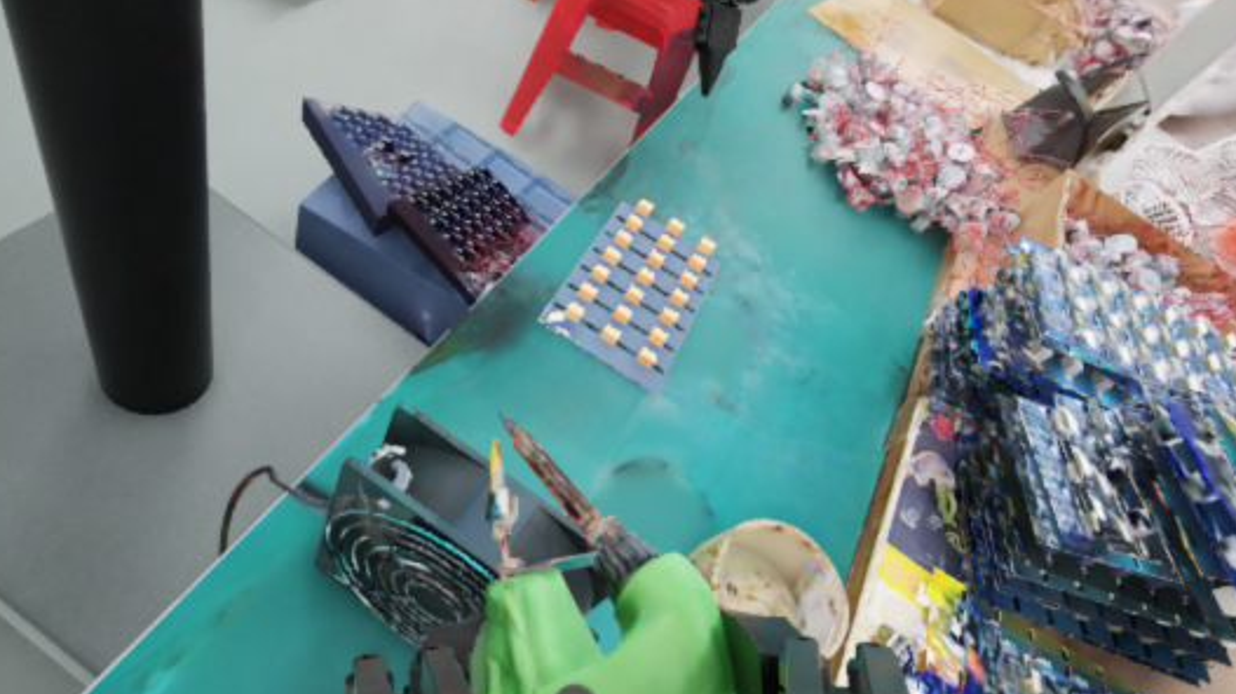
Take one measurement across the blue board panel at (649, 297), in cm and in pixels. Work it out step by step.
Real size ≈ 9.6 cm
Edges: (584, 255), (691, 324)
Apparent size = √((691 − 584)² + (324 − 255)²) = 127 px
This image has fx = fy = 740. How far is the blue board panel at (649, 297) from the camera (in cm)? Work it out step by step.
Depth = focal length × real size / apparent size = 740 × 9.6 / 127 = 55.9 cm
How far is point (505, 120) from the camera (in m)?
1.810
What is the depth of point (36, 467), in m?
0.821
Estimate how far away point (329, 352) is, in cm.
102.4
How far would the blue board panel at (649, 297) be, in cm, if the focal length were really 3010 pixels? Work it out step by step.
Depth = focal length × real size / apparent size = 3010 × 9.6 / 127 = 227.5 cm
